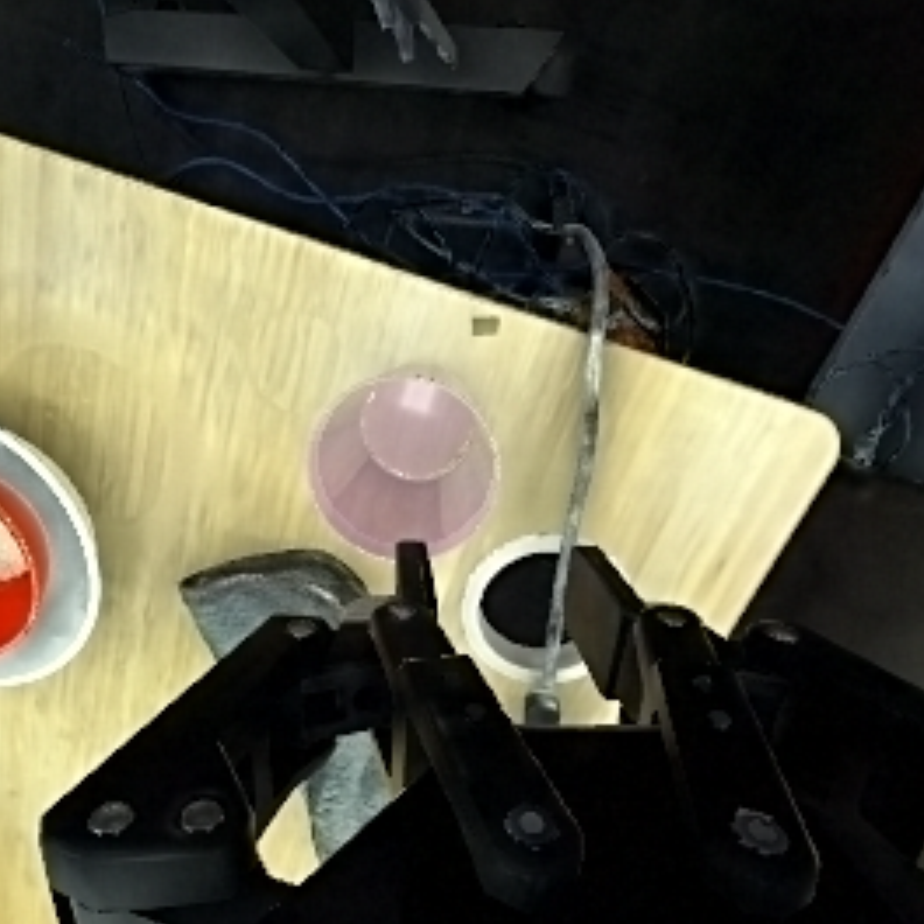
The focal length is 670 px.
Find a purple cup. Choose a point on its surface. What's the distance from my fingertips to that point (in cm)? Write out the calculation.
Where the fingertips would meet: pixel (498, 576), depth ≈ 17.3 cm
Purple cup: pixel (414, 411), depth ≈ 32.7 cm
Ahead = object depth − fingertip depth = 32.7 − 17.3 = 15.4 cm
Right of the fingertips ≈ -1.8 cm
Down from the fingertips ≈ -7.7 cm
Total distance = √(ahead² + right² + down²) = √(15.4² + (-1.8)² + (-7.7)²) = 17.3 cm
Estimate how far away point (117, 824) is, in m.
0.076
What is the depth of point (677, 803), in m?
0.085
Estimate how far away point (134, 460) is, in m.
0.356
